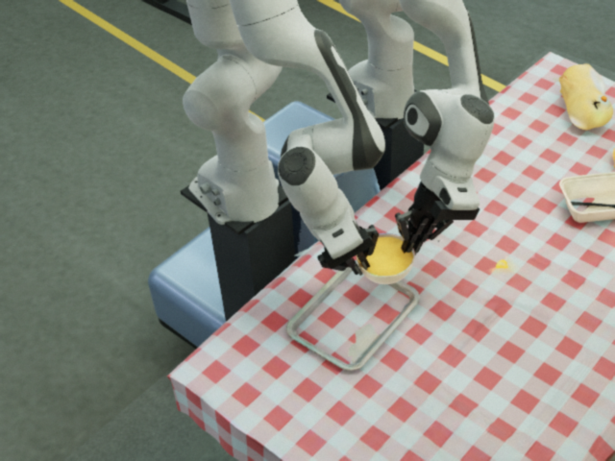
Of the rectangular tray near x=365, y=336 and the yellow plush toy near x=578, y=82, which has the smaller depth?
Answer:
rectangular tray
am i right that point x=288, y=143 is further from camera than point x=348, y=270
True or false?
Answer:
false
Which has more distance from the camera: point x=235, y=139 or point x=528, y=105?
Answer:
point x=528, y=105
